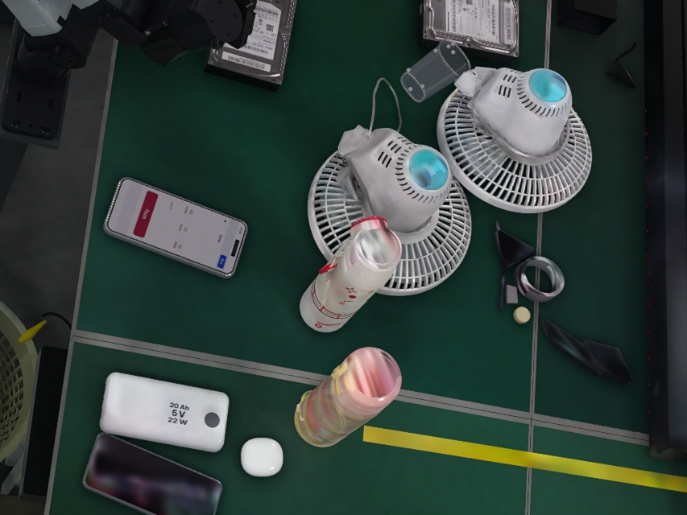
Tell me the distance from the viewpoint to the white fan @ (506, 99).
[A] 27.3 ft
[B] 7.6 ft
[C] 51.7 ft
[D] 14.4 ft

[B]

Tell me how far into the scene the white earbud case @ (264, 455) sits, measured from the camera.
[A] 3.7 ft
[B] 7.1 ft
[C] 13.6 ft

[B]

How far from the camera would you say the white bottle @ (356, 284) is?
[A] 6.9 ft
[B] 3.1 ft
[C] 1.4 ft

[A]

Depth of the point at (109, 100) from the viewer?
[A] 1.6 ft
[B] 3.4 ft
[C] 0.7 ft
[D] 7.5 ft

[D]

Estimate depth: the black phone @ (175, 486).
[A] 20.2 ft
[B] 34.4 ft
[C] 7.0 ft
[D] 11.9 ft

[C]

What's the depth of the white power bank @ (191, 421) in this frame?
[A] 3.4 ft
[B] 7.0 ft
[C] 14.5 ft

[B]

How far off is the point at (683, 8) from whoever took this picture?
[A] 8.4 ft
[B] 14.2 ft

[A]

